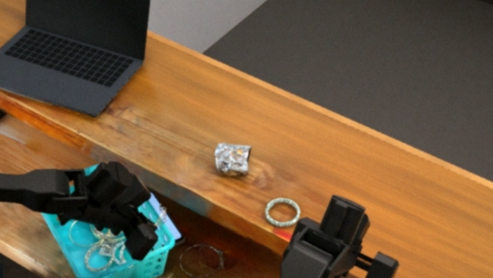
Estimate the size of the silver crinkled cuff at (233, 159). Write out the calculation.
Physical size ≈ 6.7 cm
Opposite edges: (214, 157), (247, 161)
Size in pixels = √((247 − 214)² + (161 − 157)²) = 33 px
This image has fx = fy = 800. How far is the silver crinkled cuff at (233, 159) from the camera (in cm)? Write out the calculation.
Depth = focal length × physical size / size in pixels = 800 × 6.7 / 33 = 162.4 cm
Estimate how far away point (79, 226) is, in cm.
180.1
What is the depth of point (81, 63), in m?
1.832
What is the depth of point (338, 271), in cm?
125.8
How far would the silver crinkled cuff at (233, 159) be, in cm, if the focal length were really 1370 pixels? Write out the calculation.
Depth = focal length × physical size / size in pixels = 1370 × 6.7 / 33 = 278.2 cm
